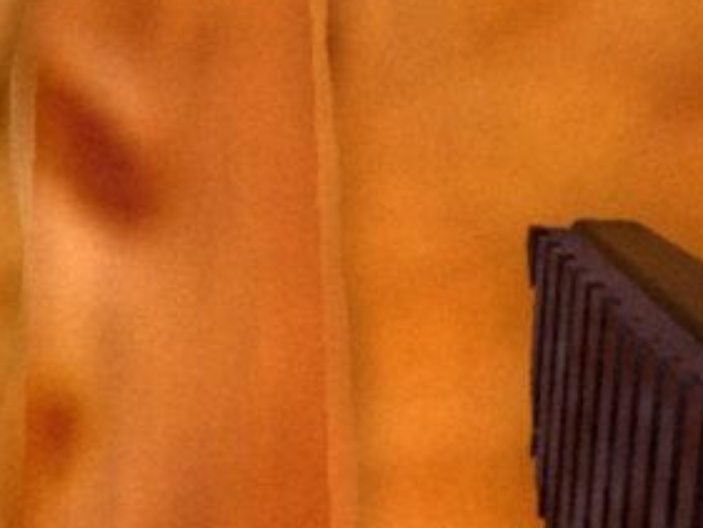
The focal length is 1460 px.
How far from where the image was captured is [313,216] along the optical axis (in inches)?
4.82

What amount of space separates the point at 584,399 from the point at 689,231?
2.1cm

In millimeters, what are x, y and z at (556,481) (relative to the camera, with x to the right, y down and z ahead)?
(15, 16, 109)

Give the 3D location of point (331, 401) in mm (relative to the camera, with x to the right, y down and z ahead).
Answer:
(-2, 12, 124)

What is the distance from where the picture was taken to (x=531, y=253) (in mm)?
118

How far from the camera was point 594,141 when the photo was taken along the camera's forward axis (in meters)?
0.117

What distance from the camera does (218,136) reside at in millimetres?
117

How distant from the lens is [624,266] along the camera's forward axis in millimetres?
103

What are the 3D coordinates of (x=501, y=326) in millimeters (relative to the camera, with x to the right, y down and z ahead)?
(12, 5, 119)

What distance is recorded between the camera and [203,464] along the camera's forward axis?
4.59 inches

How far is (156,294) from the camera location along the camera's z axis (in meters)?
0.116

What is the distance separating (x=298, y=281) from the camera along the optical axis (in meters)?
0.121

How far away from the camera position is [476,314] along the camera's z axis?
0.396 ft
